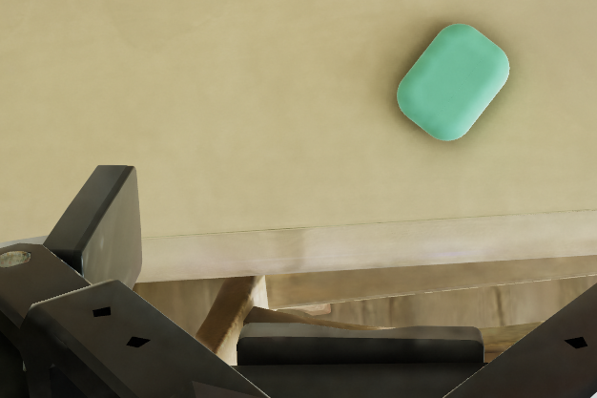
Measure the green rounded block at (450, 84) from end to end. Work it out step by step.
True size: about 6.0 cm
Edges: (418, 125), (487, 38)
Size in pixels = sqrt((487 - 418)^2 + (125 - 38)^2) = 111 px
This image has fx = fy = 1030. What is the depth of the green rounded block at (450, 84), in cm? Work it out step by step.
Distance from the camera = focal length * true size / size in pixels = 1030 * 6.0 / 111 = 55.7 cm
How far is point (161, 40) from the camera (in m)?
0.578
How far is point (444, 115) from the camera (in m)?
0.545
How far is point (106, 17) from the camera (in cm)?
58.1
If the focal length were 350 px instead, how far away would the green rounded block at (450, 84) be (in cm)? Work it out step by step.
Distance from the camera = focal length * true size / size in pixels = 350 * 6.0 / 111 = 18.9 cm
